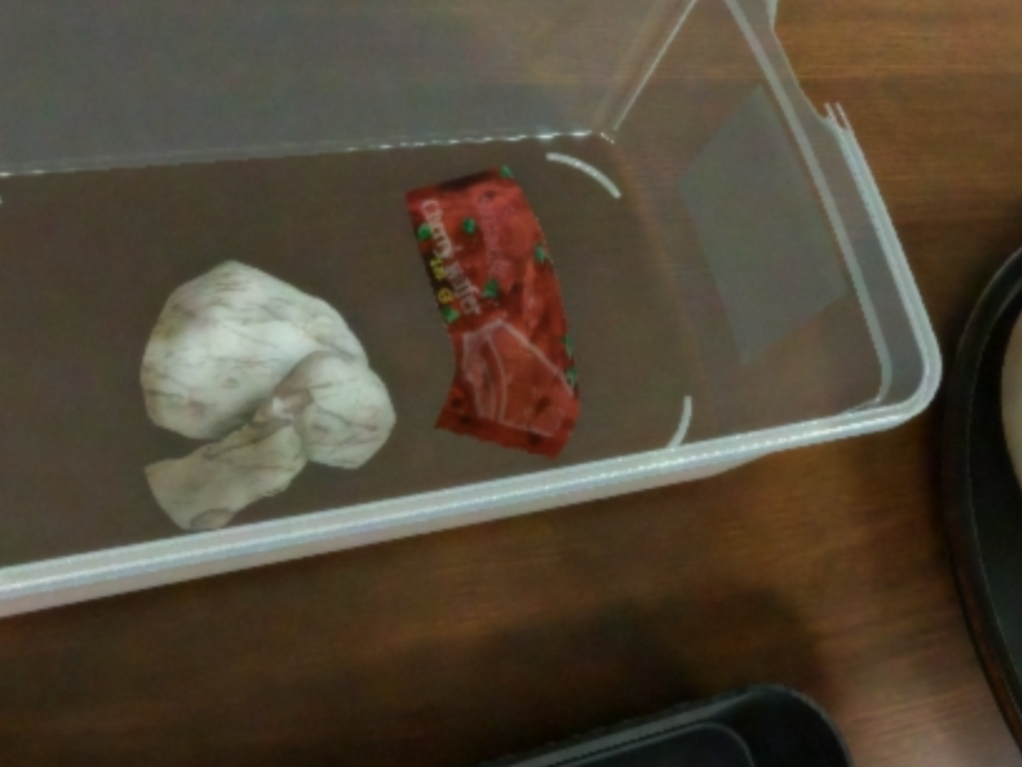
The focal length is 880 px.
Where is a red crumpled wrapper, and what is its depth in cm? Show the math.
Position in the image: (482, 312)
Opposite edges: (443, 322), (563, 307)
Size in the image = √((563 − 443)² + (322 − 307)²) = 121 px
Actual size ≈ 4.4 cm
Distance from the camera = focal length × actual size / size in the image = 880 × 4.4 / 121 = 32.0 cm
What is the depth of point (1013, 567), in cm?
34.4
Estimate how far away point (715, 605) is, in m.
0.317
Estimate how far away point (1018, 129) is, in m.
0.451
